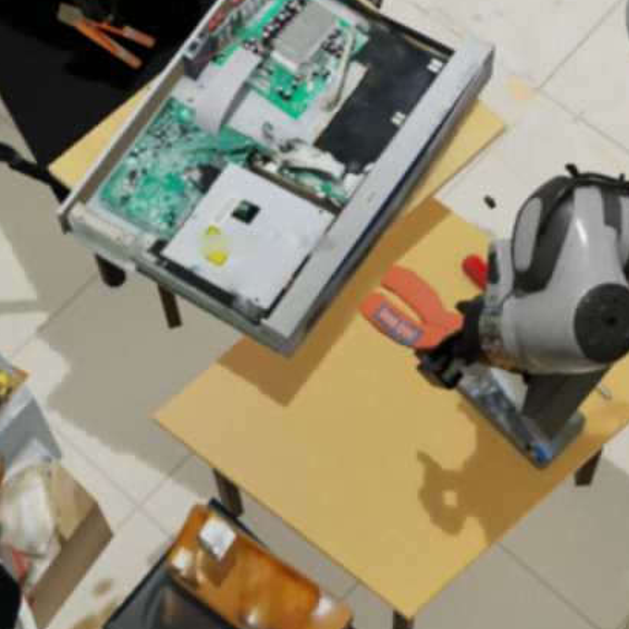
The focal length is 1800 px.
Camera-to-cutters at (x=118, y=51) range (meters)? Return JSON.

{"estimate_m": 2.33}

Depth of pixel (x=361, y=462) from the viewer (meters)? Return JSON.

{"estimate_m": 2.08}

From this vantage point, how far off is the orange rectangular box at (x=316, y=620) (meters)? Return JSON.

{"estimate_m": 1.98}

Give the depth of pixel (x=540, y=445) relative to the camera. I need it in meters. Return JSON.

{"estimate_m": 2.05}

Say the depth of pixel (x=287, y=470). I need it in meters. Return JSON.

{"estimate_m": 2.08}

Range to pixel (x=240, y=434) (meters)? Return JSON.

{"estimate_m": 2.10}

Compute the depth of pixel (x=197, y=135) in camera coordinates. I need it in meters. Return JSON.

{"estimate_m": 2.13}

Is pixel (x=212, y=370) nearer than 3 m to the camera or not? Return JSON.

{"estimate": true}

